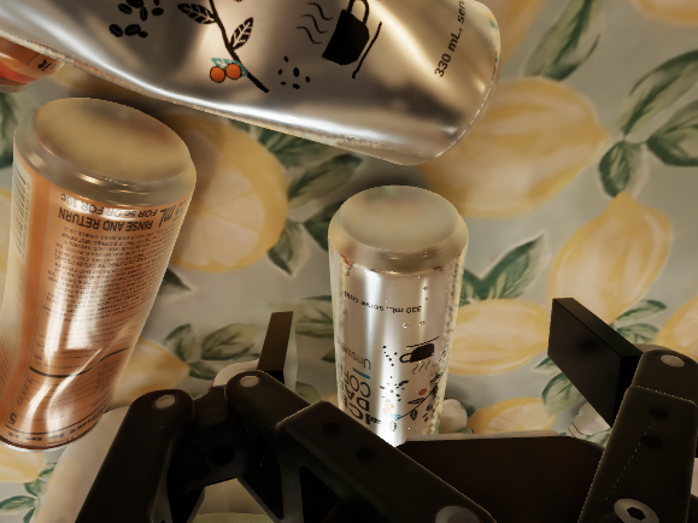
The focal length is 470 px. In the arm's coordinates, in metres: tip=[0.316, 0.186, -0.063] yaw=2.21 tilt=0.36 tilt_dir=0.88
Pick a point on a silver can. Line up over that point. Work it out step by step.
Silver can: pixel (392, 368)
Going straight down, the gripper lands at: (410, 298)
Gap right in the image ≈ -0.005 m
Gap up in the image ≈ -0.040 m
Image right, in the arm's axes = (cos(yaw), sin(yaw)) = (cos(2.21), sin(2.21)) = (-0.597, 0.803)
Image up, in the arm's axes = (-sin(yaw), cos(yaw)) = (-0.803, -0.597)
Move = gap right × image right + gap up × image up = -0.005 × (-0.597, 0.803) + (-0.040) × (-0.803, -0.597) = (0.035, 0.020) m
New position = tip + move = (0.316, 0.186) + (0.035, 0.020) = (0.351, 0.206) m
Distance to move = √(0.035² + 0.020²) = 0.040 m
Lined up to begin with (within 0.02 m)? 0.040 ≥ 0.02, so no
